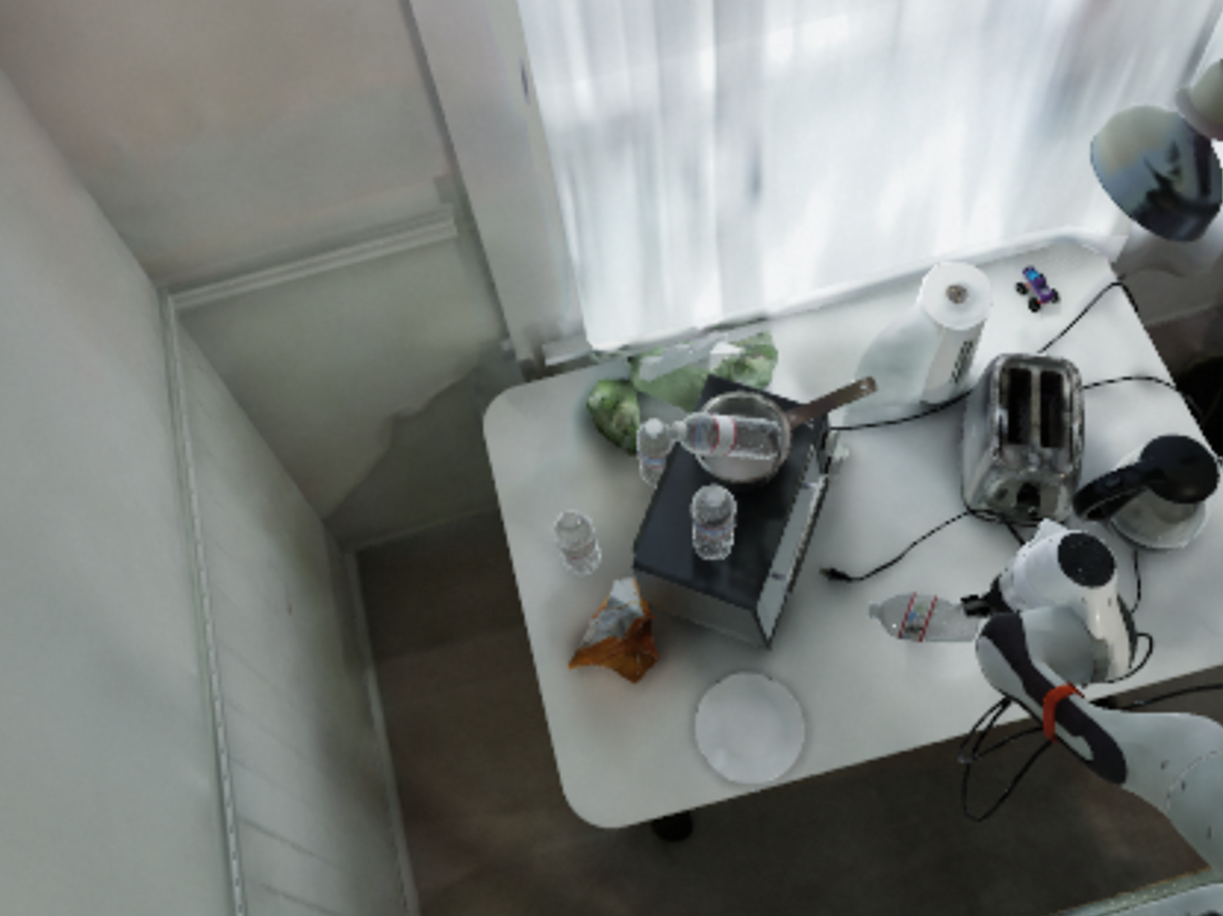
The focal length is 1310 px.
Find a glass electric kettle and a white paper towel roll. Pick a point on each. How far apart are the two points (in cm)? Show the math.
Glass electric kettle: pixel (1153, 505), depth ≈ 202.0 cm
White paper towel roll: pixel (909, 375), depth ≈ 225.6 cm
Gap across the image ≈ 36.5 cm
Depth gap = 225.6 - 202.0 = 23.6 cm
Total distance = √(gap across the image² + depth gap²) = √(36.5² + 23.6²) = 43.5 cm
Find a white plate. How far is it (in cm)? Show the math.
Location: (761, 746)
Opposite edges: (696, 728), (803, 728)
Size in the image = 803 - 696 = 107 px
True size ≈ 16.8 cm
Depth = focal length × true size / size in the image = 1310 × 16.8 / 107 = 205.7 cm
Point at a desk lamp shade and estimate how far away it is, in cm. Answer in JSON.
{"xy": [1186, 198], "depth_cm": 181.7}
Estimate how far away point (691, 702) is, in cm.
211.7
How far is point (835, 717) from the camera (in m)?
2.080
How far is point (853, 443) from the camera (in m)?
2.310
